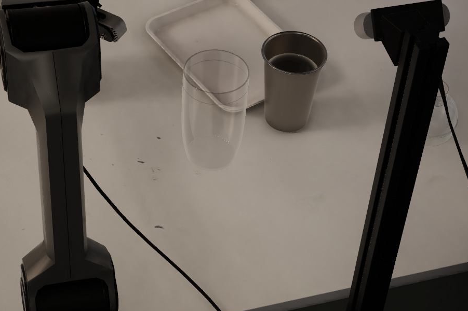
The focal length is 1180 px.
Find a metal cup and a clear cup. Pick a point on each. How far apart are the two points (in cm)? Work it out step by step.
Metal cup: pixel (285, 67), depth ≈ 163.6 cm
Clear cup: pixel (203, 77), depth ≈ 158.1 cm
Gap across the image ≈ 11.3 cm
Depth gap = 163.6 − 158.1 = 5.5 cm
Distance = √(gap across the image² + depth gap²) = √(11.3² + 5.5²) = 12.6 cm
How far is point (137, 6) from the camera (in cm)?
184.9
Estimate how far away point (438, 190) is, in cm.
161.4
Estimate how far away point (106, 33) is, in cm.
147.7
